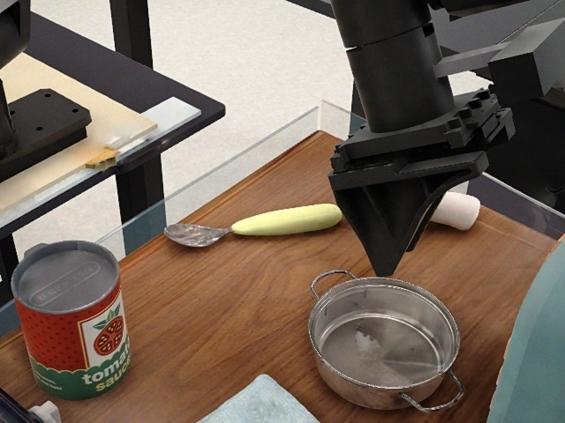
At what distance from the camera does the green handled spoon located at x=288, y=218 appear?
Approximately 67 cm.
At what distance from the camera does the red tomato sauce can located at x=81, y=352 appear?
Approximately 51 cm.
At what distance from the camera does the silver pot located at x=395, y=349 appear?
Approximately 58 cm.
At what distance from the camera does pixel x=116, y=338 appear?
Approximately 53 cm.
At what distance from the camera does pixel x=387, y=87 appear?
Approximately 51 cm.
